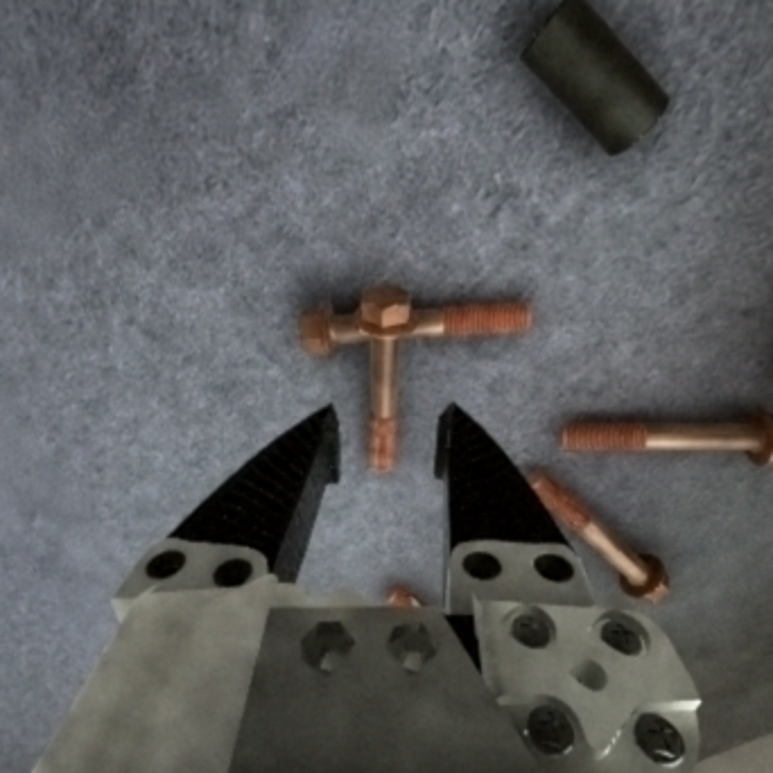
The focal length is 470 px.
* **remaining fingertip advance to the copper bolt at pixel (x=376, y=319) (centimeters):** 2
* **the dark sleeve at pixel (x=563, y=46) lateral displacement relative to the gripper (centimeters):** 3 to the right
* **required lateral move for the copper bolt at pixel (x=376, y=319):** left
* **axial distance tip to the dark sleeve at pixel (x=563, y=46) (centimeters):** 3
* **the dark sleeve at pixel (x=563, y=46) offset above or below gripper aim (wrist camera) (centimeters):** 9 up
